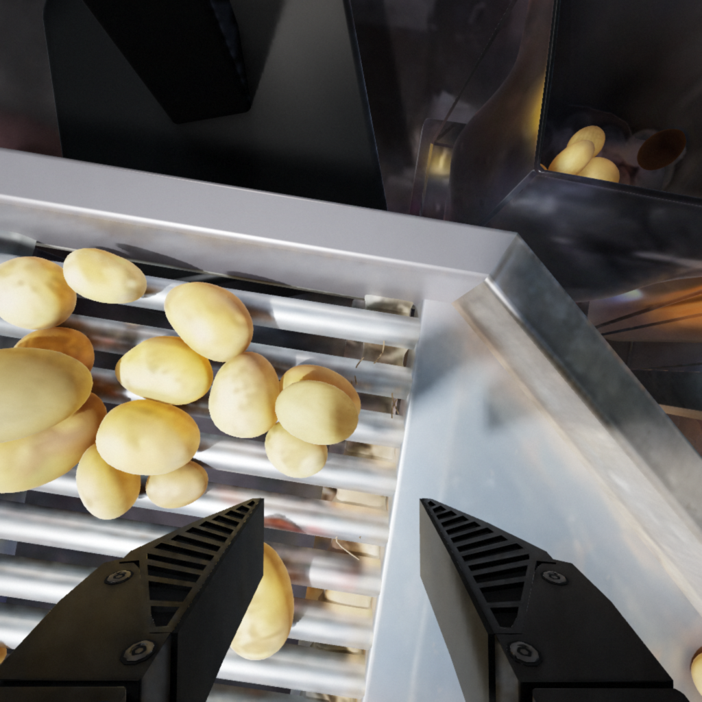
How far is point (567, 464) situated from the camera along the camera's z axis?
22.7 cm

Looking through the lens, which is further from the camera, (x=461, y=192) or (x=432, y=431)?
(x=461, y=192)

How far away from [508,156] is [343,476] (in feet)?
1.068

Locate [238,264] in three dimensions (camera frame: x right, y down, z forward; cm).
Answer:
(-6.8, -5.2, 21.8)

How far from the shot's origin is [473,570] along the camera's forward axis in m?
0.087

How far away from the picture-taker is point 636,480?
18.6cm

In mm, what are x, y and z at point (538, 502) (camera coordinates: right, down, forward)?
(117, 95, 225)

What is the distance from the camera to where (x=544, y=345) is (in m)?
0.172

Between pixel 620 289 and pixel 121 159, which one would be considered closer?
pixel 620 289

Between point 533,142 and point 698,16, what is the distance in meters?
0.298

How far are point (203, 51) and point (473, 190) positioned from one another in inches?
17.55

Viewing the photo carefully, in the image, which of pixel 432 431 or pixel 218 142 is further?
pixel 218 142

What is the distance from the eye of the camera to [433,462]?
8.71 inches

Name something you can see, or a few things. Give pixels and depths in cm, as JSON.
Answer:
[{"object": "potato", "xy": [245, 397], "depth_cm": 18.6}]

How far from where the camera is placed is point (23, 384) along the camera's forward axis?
0.167 meters

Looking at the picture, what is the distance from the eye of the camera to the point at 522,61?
0.353m

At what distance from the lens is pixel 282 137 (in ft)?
2.153

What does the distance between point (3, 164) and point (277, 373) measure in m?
0.167
